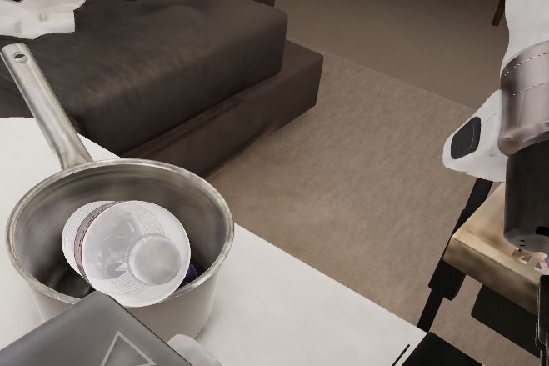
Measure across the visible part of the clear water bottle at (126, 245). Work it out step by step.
Physical span ≈ 6.1 cm
Edge pixels: (126, 201), (126, 305)
Apparent span = 305 - 201 = 104 px
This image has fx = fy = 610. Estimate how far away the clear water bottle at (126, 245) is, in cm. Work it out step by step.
Distance from the camera = focal length · physical span / apparent span = 610 · 6.1 / 104 = 35.8 cm
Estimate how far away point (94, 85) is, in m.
1.29
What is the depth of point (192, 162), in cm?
164.1
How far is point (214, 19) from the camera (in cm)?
160.3
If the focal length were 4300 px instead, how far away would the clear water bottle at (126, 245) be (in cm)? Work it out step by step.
Distance from the camera = focal length · physical span / apparent span = 4300 · 6.1 / 104 = 252.2 cm
